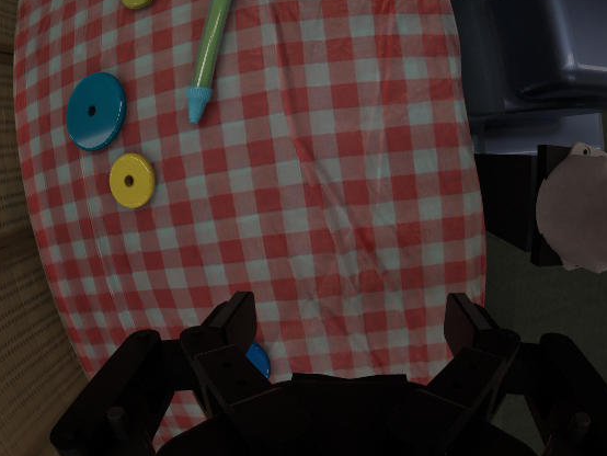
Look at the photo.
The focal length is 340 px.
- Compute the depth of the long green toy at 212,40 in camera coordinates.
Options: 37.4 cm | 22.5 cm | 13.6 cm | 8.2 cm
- 37.4 cm
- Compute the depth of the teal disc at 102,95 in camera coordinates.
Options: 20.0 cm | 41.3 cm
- 41.3 cm
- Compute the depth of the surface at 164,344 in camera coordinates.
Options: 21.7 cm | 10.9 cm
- 10.9 cm
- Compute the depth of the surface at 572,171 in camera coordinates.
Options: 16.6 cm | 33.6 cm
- 33.6 cm
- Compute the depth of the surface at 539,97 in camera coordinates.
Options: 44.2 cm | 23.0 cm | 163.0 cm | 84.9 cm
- 44.2 cm
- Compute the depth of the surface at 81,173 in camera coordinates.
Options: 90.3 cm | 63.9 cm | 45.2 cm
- 45.2 cm
